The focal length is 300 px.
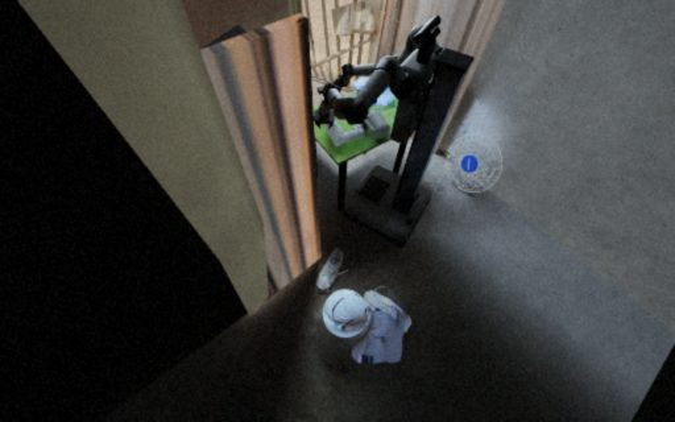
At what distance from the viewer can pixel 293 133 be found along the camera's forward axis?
0.990 metres

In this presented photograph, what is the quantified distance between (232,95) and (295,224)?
0.784m

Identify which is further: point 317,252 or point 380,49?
point 380,49

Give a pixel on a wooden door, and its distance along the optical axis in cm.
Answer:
[257,95], 79.5 cm

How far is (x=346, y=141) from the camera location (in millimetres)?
1709

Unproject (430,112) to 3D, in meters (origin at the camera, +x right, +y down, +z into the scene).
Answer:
(0.427, -0.451, 1.369)

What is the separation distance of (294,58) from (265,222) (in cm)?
66.1

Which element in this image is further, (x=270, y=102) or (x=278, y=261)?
(x=278, y=261)

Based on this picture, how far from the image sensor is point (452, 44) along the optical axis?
1911 millimetres

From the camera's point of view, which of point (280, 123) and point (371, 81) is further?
point (371, 81)

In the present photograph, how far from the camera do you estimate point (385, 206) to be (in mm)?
2039

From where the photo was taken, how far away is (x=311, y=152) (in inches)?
44.56

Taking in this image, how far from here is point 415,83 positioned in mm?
1207

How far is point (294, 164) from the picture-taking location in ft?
3.633

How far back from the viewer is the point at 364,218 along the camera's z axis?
79.27 inches

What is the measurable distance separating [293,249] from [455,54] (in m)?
1.179

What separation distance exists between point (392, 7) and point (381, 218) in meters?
1.469

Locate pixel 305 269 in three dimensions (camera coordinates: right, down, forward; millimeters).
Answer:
(-212, 386, 1961)
